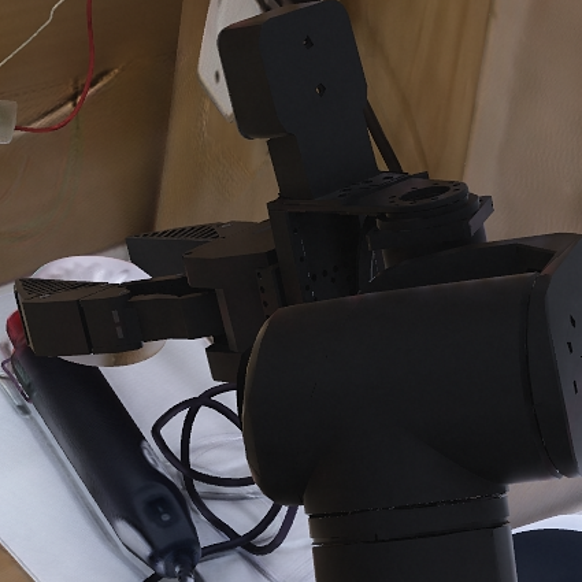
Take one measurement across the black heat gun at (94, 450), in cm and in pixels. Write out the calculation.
Real size: about 4.0 cm
Endpoints: (72, 466), (135, 423)
Size in the image = sqrt((135 - 72)^2 + (466 - 423)^2) = 76 px
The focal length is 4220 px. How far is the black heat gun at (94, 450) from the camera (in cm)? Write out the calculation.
Depth = focal length * real size / size in the image = 4220 * 4.0 / 76 = 222.1 cm
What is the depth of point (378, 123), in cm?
208.7
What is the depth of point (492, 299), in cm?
154.1
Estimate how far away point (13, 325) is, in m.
2.30
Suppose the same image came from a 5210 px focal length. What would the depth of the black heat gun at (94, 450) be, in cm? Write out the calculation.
Depth = focal length * real size / size in the image = 5210 * 4.0 / 76 = 274.2 cm
